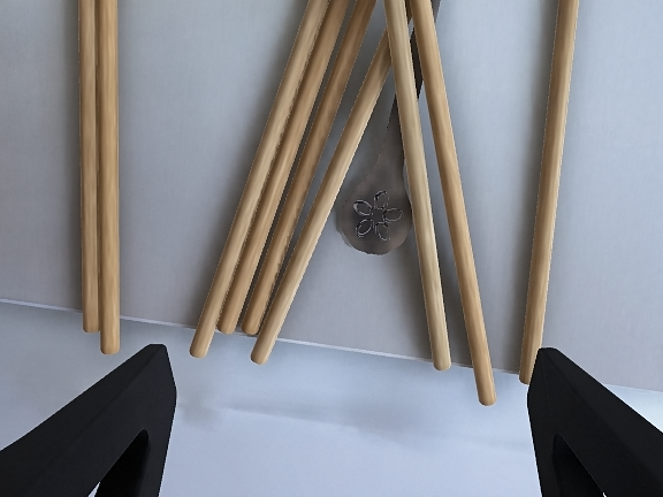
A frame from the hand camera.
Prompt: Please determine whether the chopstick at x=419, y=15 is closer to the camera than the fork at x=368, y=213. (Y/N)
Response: Y

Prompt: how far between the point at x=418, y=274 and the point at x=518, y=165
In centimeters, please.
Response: roughly 5.5cm

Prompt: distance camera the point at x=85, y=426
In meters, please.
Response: 0.078m, roughly.

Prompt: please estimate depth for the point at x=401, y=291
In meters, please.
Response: It's about 0.228m away.

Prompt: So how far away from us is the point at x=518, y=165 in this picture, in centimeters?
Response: The depth is 21.6cm.

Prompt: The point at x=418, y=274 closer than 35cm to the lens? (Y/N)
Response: Y

